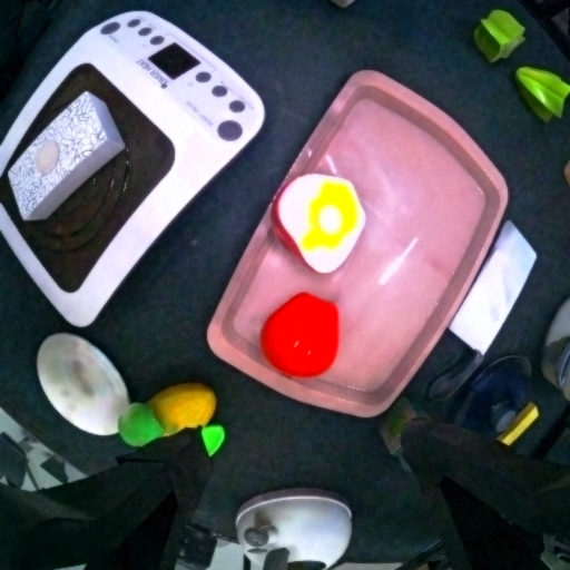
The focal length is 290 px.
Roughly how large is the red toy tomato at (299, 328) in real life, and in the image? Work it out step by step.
Physical size ≈ 5.2 cm
Edge pixels: (299, 293), (299, 377)
Size in pixels = 377 − 293 = 84 px
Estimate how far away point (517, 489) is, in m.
0.031
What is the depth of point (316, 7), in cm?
13.9
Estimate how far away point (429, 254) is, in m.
0.182
